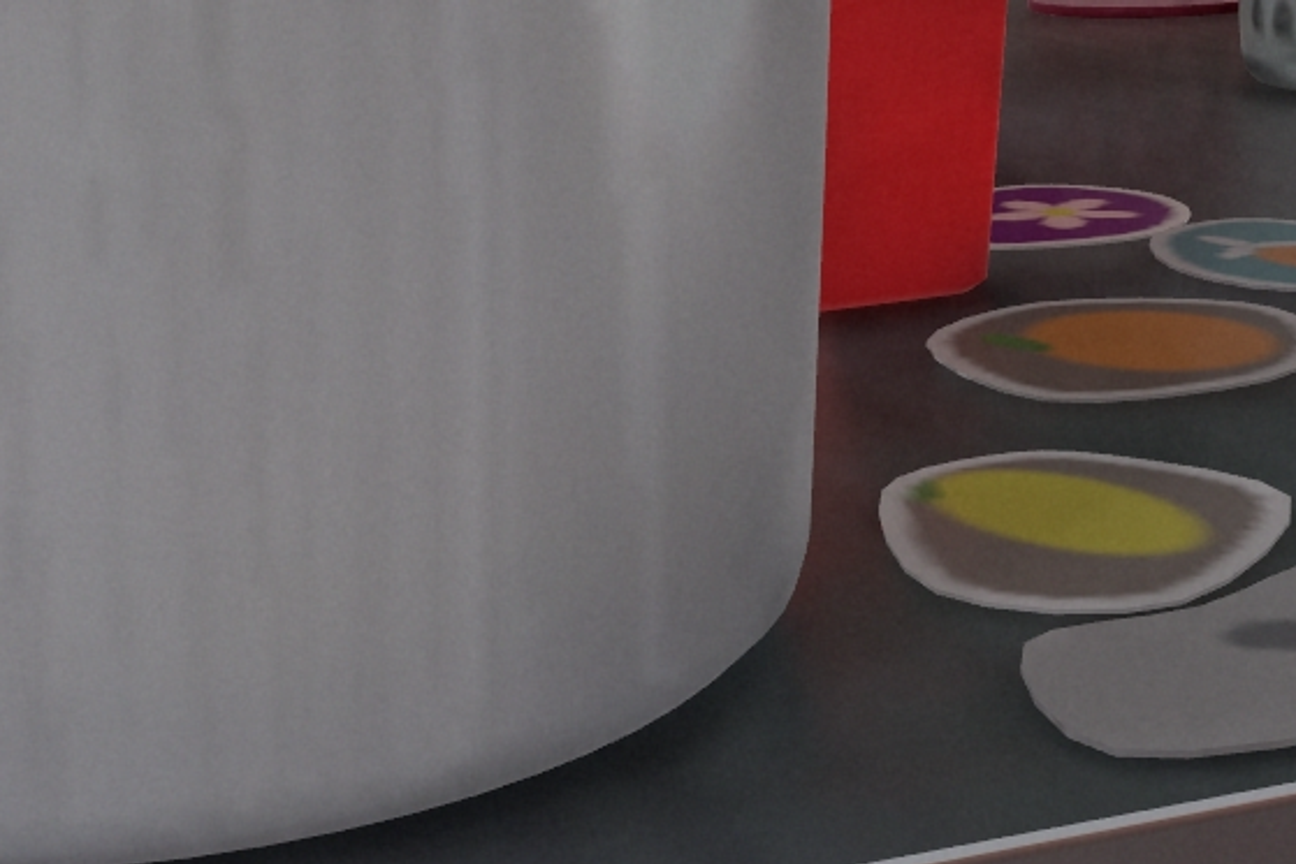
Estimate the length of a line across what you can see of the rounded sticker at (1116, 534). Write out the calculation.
Real size ~ 4.5 cm
Endpoints: (881, 523), (1274, 543)
Size in pixels = sqrt((1274 - 881)**2 + (543 - 523)**2) = 394 px
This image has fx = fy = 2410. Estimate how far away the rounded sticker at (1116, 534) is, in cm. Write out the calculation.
Depth = focal length * real size / size in pixels = 2410 * 4.5 / 394 = 27.5 cm
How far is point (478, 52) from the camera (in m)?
0.19
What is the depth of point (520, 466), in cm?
20.1
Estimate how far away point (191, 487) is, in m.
0.19
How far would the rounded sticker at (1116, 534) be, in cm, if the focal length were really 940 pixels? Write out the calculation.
Depth = focal length * real size / size in pixels = 940 * 4.5 / 394 = 10.7 cm
